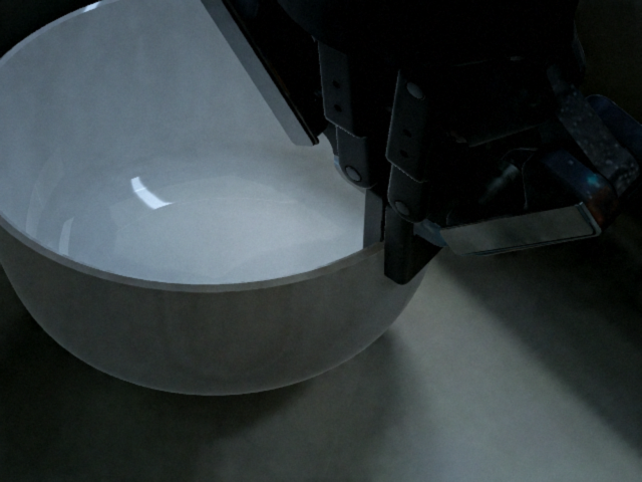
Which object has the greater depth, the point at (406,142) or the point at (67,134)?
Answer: The point at (67,134) is more distant.
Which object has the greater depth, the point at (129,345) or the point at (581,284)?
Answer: The point at (581,284) is more distant.
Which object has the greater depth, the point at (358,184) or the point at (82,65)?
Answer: The point at (82,65) is more distant.
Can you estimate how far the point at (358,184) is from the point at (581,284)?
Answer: Around 150 millimeters.
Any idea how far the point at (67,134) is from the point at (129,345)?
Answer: 105 millimeters
